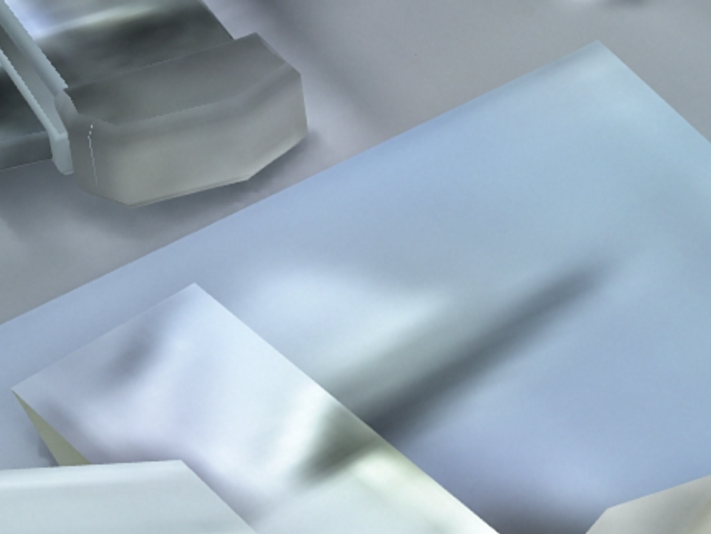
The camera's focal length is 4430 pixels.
Input: Tell me the distance between the camera and the point at column 185, row 33.
a. 15.4 centimetres
b. 7.4 centimetres
c. 66.8 centimetres
d. 32.1 centimetres
Output: c
Input: Depth reading at the point at column 296, row 451?
a. 17.2 centimetres
b. 9.6 centimetres
c. 31.1 centimetres
d. 56.1 centimetres
Output: d
Input: At what distance from the camera does the point at column 323, row 402 appear?
a. 56.9 centimetres
b. 37.3 centimetres
Output: a
Input: Between the point at column 323, row 402 and the point at column 2, row 62, what's the distance?
a. 6.5 centimetres
b. 12.7 centimetres
Output: b
Input: Next, the distance between the point at column 185, row 33 and the point at column 97, row 141.
a. 3.0 centimetres
b. 6.5 centimetres
Output: a
Input: What's the z-distance of the point at column 2, row 62 from the camera?
a. 441.9 centimetres
b. 67.5 centimetres
c. 236.2 centimetres
d. 126.3 centimetres
Output: b
